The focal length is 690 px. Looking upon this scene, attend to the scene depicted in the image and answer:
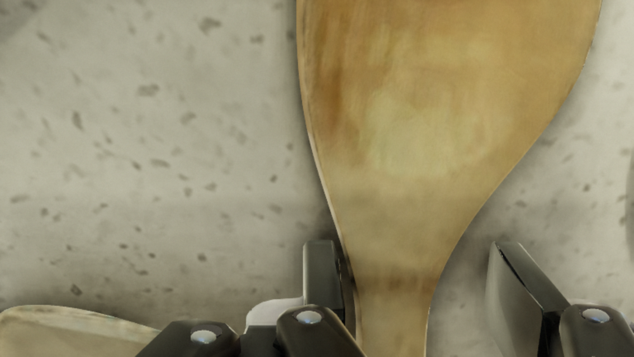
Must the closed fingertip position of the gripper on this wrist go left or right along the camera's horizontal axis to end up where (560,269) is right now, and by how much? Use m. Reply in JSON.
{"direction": "right", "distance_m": 0.041}

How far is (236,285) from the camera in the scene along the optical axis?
174mm

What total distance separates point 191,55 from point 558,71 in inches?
2.97

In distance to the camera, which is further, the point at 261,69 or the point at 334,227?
the point at 334,227

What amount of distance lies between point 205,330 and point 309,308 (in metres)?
0.02

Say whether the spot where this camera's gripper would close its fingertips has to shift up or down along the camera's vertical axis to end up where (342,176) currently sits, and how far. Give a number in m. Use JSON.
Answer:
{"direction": "up", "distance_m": 0.024}

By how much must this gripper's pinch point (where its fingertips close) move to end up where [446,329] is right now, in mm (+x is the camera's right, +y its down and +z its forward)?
(13, 17, 14)

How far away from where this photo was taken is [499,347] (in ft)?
0.53

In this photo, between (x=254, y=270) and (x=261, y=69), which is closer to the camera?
(x=261, y=69)

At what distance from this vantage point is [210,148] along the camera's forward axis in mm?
155

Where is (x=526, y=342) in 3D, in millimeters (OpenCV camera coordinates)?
(43, 34, 142)

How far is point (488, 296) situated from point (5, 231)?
0.383 ft

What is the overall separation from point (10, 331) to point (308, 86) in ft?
0.30

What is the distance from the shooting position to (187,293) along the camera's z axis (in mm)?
174

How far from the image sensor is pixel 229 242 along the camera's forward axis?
0.17 metres

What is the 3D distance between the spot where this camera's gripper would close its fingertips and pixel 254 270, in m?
0.04

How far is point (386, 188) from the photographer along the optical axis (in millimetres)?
150

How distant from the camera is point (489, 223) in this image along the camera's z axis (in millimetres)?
169

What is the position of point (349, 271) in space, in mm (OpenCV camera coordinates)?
(8, 22, 161)

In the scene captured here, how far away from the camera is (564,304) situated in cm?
13.6

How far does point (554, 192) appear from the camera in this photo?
166 millimetres

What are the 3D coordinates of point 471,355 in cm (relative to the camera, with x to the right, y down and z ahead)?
(4.3, 4.9, 19.1)

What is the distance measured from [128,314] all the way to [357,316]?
0.06 m

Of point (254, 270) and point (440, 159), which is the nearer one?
point (440, 159)

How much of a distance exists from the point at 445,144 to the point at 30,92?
88 mm
